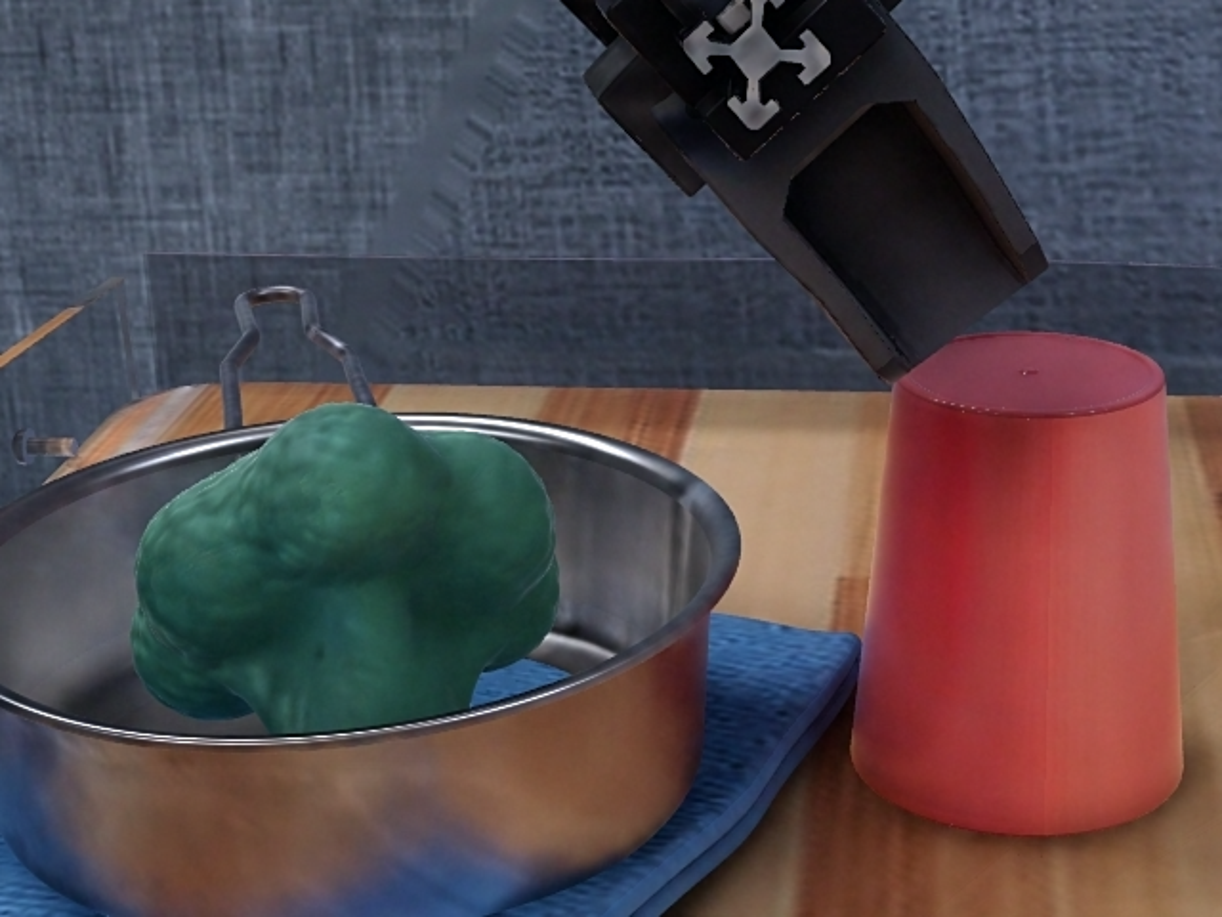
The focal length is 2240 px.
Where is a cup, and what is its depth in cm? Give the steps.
Pixel: (1047, 707)
Edges: (1016, 332), (1016, 836)
Size in pixels = 836 - 332 = 504 px
Actual size ~ 6.3 cm
Depth = focal length * actual size / size in pixels = 2240 * 6.3 / 504 = 28.0 cm
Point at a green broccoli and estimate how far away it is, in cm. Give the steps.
Pixel: (346, 623)
Edges: (135, 581), (553, 550)
Size in pixels = sqrt((553 - 135)**2 + (581 - 550)**2) = 419 px
Actual size ~ 4.7 cm
Depth = focal length * actual size / size in pixels = 2240 * 4.7 / 419 = 25.1 cm
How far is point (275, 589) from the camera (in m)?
0.246
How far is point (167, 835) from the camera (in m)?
0.233
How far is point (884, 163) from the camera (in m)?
0.229
